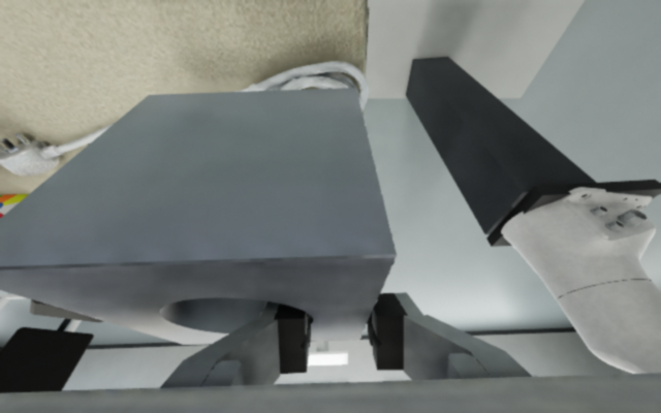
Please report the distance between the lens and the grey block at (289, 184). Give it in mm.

Roughly 55 mm from the viewpoint.

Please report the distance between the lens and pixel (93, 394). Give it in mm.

Roughly 33 mm from the viewpoint.

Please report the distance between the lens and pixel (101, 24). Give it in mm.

Roughly 171 mm from the viewpoint.

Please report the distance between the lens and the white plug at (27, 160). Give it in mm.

Roughly 230 mm from the viewpoint.

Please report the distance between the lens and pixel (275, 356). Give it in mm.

Roughly 65 mm from the viewpoint.

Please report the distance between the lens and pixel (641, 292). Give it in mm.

Roughly 289 mm from the viewpoint.

